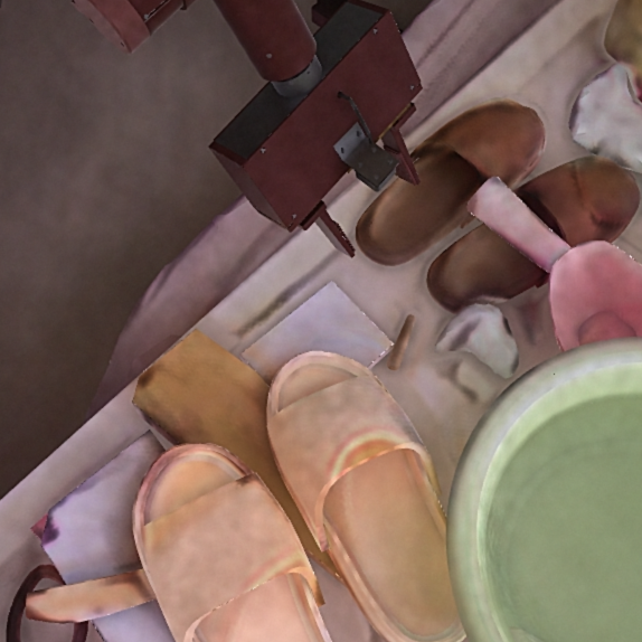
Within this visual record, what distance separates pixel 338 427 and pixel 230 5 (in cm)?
35.4

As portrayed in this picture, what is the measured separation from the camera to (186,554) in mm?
699

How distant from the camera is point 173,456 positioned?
0.761 m

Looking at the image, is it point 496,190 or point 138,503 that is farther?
point 496,190

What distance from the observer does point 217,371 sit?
87.1 cm

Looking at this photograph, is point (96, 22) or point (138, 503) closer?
point (96, 22)

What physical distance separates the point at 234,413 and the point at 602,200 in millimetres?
433

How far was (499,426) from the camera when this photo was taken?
755 mm

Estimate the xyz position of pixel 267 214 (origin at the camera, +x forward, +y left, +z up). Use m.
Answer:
(0.696, 0.041, 0.083)

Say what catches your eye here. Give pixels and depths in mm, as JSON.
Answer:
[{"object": "pink scoop", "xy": [589, 294], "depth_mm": 907}, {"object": "brown slipper", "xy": [472, 139], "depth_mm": 952}, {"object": "beige slipper", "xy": [215, 605], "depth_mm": 681}]

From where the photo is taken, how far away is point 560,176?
93.9 cm

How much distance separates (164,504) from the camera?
29.74 inches

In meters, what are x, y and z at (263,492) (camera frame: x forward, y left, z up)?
(0.744, 0.047, -0.140)

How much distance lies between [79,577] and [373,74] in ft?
1.551

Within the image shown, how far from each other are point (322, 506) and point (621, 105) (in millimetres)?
587

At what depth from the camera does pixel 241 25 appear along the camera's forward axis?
23.13 inches

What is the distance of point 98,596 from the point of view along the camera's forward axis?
0.735 metres

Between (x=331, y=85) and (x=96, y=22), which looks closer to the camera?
(x=96, y=22)
